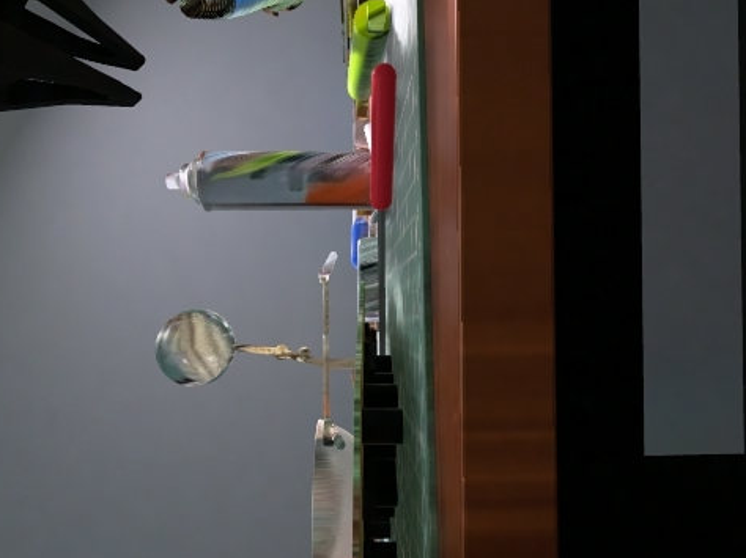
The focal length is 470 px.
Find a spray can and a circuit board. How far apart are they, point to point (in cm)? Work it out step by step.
Spray can: pixel (230, 178), depth ≈ 35.1 cm
Circuit board: pixel (370, 473), depth ≈ 14.4 cm
Gap in the image plane ≈ 15.9 cm
Depth gap = 35.1 − 14.4 = 20.7 cm
Straight-line distance = √(gap in the image plane² + depth gap²) = √(15.9² + 20.7²) = 26.1 cm
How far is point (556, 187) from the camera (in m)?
0.68
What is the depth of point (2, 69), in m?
0.21
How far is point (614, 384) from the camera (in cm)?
68.3
